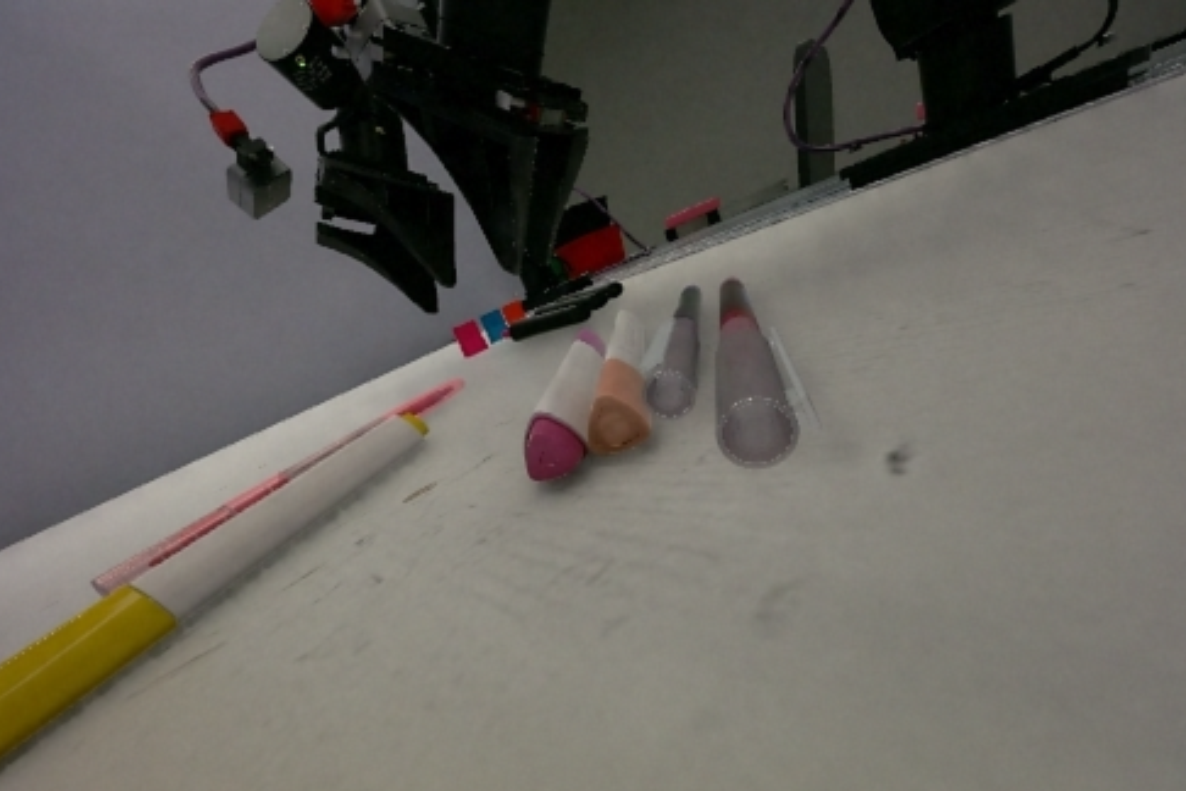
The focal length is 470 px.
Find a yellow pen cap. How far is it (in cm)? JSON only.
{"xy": [96, 648], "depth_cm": 8.8}
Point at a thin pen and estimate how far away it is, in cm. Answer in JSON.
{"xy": [298, 506], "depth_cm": 12.7}
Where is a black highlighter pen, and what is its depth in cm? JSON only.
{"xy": [577, 316], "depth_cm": 33.7}
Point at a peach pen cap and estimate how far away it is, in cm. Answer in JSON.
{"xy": [628, 421], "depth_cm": 9.0}
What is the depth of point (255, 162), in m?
0.352
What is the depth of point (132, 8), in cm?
69.1
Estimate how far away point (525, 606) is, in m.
0.060
